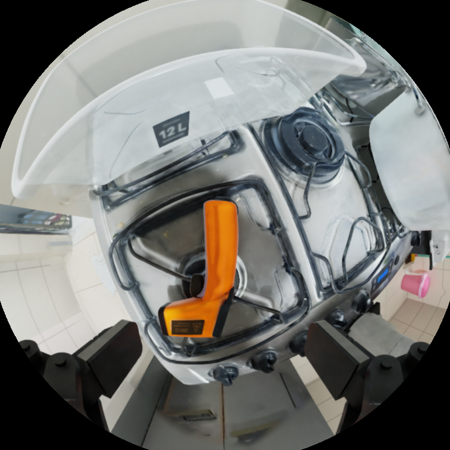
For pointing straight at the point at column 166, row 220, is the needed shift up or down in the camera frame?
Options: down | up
up
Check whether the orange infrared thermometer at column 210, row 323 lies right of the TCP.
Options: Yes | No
No
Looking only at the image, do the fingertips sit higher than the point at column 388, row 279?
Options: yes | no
no
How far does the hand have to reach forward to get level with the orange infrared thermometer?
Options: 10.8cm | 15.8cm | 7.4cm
7.4cm
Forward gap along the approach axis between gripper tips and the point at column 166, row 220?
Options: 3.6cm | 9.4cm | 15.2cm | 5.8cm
15.2cm
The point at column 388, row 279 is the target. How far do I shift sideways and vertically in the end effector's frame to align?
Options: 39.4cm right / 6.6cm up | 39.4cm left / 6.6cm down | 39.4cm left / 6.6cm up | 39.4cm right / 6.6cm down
39.4cm right / 6.6cm down
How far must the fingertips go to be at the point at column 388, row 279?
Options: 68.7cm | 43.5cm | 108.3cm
43.5cm
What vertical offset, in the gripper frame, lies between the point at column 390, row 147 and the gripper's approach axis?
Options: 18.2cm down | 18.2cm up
18.2cm up
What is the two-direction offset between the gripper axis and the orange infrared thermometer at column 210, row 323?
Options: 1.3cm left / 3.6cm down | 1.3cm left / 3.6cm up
1.3cm left / 3.6cm down
